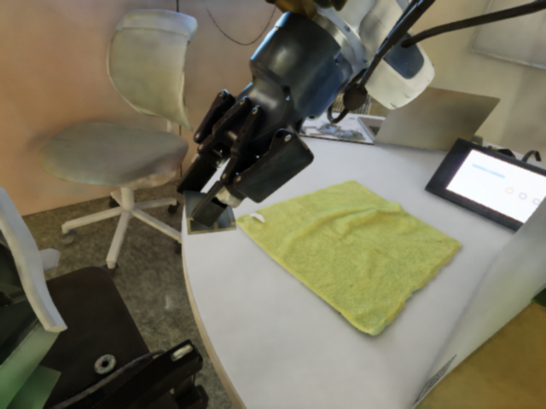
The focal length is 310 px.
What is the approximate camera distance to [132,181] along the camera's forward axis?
1.07 m

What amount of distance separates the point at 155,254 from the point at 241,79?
1.11m

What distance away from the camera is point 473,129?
984 millimetres

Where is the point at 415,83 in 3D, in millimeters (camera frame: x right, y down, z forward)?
(102, -87, 221)

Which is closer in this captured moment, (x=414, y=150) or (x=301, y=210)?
(x=301, y=210)

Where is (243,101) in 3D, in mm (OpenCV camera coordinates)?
(-25, -86, 256)

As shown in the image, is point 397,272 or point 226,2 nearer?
point 397,272

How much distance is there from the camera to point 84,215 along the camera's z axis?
5.105ft

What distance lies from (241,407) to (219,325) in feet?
0.33

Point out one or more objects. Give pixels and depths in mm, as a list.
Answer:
- yellow cloth (368, 248): 580 mm
- black tablet (461, 171): 806 mm
- chair (154, 156): 1201 mm

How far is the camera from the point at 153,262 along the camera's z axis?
138.5 centimetres

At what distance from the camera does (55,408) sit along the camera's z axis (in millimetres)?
237

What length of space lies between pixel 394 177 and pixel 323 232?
364 mm

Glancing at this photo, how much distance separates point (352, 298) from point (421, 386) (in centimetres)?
13.7

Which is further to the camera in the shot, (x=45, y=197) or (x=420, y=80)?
(x=45, y=197)

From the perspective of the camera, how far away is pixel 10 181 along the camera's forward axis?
137.0 cm

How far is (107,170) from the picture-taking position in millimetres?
1079

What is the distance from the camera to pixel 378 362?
1.331 feet
